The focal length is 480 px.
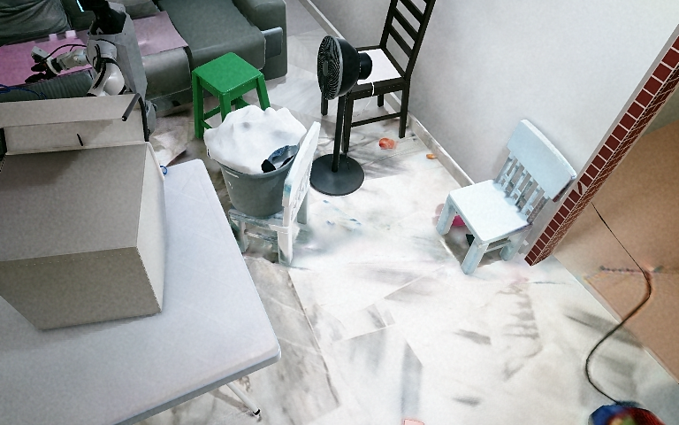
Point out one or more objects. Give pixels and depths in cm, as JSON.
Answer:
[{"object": "fan", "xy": [344, 180], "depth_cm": 263.1}, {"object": "dark wooden chair", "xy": [386, 73], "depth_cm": 257.3}, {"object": "green stool", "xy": [232, 76], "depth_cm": 243.6}, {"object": "white cloth", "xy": [246, 132], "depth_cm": 185.7}, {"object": "light grey box", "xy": [112, 251], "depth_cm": 108.4}]

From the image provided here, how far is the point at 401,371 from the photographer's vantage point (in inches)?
79.31

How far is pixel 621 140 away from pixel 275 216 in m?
1.371

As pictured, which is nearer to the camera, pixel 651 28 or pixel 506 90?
pixel 651 28

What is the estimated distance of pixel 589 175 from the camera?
1888 millimetres

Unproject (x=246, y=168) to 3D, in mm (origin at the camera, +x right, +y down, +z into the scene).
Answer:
(-352, -165, 1815)

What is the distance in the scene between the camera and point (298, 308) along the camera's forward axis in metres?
2.163

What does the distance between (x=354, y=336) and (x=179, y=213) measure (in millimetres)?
970

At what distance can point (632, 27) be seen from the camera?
5.135 feet

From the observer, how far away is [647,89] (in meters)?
1.569

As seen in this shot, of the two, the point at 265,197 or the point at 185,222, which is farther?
the point at 265,197

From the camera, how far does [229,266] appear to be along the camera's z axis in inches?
56.19

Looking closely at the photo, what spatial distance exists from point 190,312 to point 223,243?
0.772ft

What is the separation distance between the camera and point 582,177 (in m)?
1.920

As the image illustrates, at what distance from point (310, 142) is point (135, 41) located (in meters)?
0.720

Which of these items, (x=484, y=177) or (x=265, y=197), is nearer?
(x=265, y=197)

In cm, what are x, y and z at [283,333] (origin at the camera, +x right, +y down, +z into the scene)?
(-24.3, 52.3, 208.5)

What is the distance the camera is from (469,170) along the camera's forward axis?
2.605 meters
